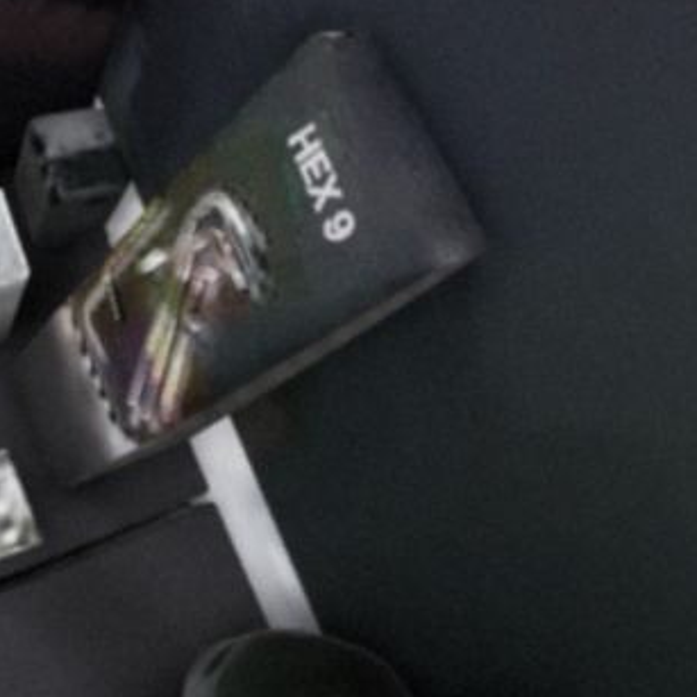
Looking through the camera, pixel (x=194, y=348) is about 290 mm away.
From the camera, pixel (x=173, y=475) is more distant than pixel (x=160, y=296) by 168 mm.
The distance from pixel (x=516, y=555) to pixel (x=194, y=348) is 164 mm.
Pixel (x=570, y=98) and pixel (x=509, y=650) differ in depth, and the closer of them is pixel (x=570, y=98).
